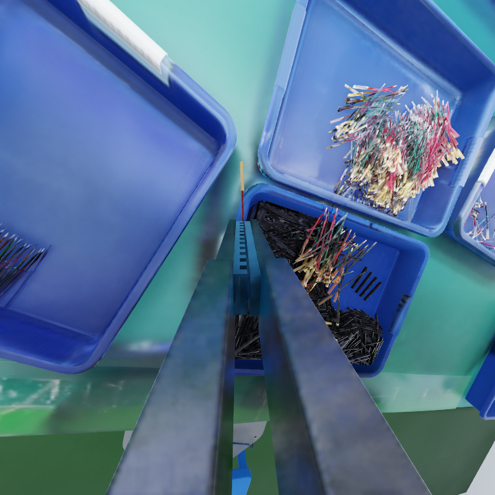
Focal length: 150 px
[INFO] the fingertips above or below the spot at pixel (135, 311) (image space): Above.
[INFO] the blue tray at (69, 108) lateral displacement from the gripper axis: 11 cm to the left.
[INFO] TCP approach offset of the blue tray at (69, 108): 6 cm.
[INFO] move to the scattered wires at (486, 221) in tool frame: 33 cm to the right, then 3 cm down, then 10 cm forward.
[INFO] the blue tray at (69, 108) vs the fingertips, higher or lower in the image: Higher.
